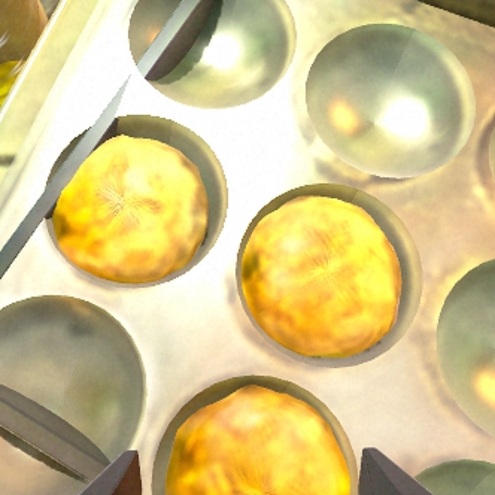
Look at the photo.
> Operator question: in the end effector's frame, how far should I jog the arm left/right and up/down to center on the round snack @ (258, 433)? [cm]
0.4cm to the right; 1.6cm down
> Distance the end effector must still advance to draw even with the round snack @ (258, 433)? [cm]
approx. 3.1cm
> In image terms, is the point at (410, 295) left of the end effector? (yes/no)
no
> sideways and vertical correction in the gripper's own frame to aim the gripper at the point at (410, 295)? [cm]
5.8cm to the right; 1.7cm up
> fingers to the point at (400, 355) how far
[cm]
approx. 7.0cm
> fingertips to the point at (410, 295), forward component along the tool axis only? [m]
approx. 0.062m
